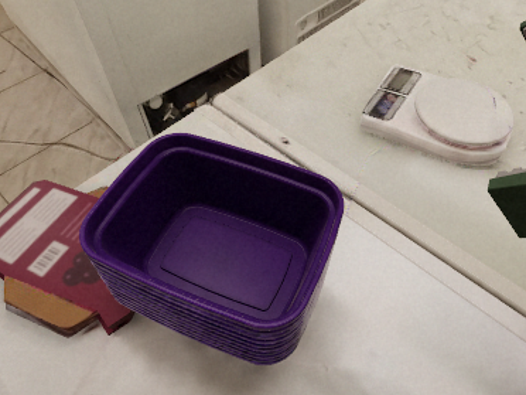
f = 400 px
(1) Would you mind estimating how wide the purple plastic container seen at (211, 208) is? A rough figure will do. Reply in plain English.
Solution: My estimate is 17 cm.
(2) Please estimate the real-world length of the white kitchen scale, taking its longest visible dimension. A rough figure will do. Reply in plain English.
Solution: I'd say 18 cm.
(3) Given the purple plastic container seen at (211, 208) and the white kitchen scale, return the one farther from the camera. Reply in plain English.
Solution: The white kitchen scale, by depth.
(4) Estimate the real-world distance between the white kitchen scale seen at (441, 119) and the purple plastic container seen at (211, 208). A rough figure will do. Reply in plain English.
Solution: 31 cm or so.
